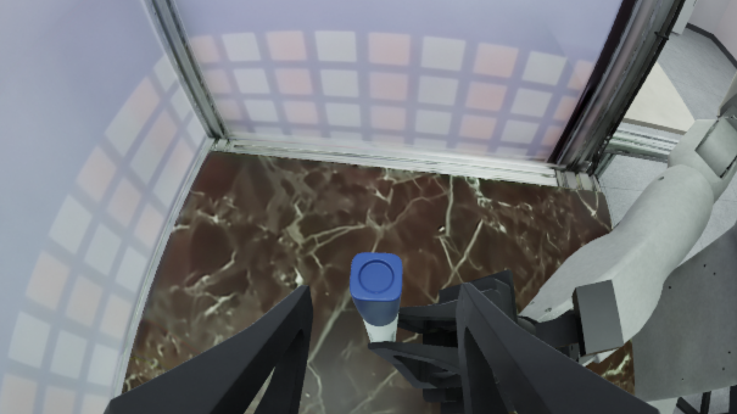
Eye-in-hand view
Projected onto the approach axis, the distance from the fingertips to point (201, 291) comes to 22.1cm.
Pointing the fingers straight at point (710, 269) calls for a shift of 39.8cm right and 13.7cm down.
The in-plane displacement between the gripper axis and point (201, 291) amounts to 26.3cm left and 23.0cm down.
